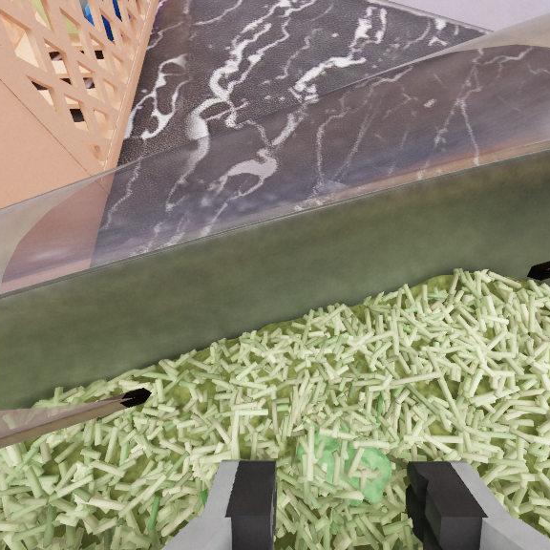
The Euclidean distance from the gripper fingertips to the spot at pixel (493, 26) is 31.8 cm.
